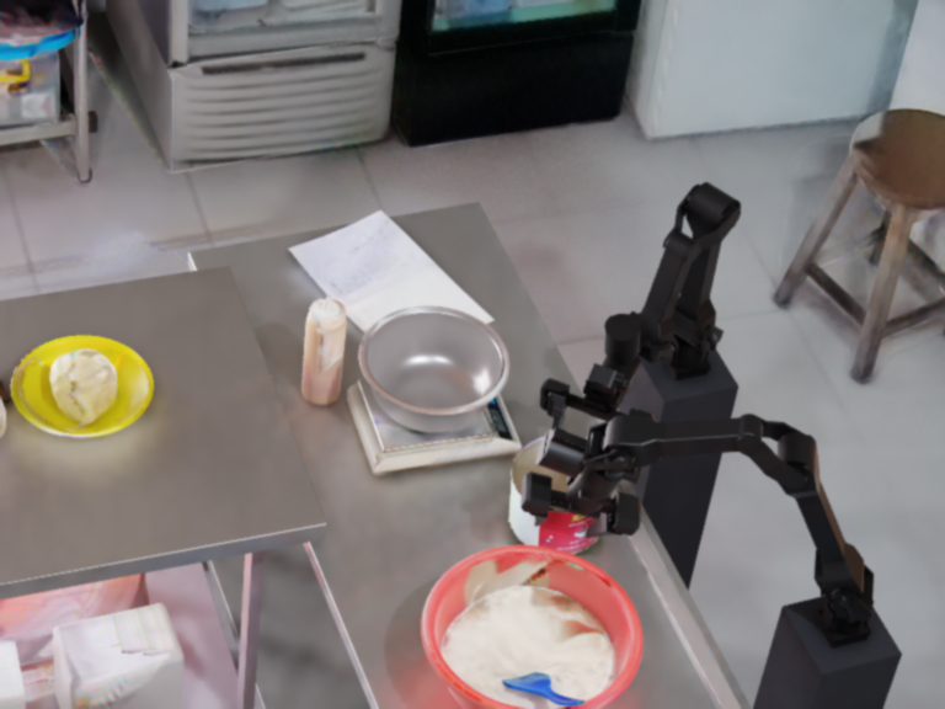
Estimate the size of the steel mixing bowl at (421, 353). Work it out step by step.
True size ≈ 23.3 cm
Edge pixels: (384, 316), (481, 413)
Size in pixels = √((481 - 384)² + (413 - 316)²) = 137 px
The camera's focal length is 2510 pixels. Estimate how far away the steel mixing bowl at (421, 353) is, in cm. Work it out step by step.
Depth = focal length × true size / size in pixels = 2510 × 23.3 / 137 = 426.9 cm
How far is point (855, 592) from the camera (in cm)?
380.3
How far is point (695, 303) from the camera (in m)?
4.141
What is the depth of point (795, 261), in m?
5.536
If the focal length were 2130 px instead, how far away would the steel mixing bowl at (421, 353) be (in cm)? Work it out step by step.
Depth = focal length × true size / size in pixels = 2130 × 23.3 / 137 = 362.3 cm
